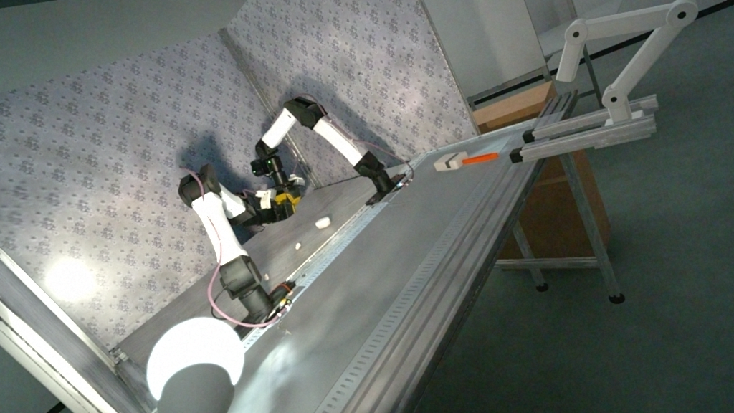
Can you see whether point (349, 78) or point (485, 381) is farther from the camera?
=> point (349, 78)
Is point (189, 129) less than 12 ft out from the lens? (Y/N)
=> Y
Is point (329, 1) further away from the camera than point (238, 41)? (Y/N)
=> N
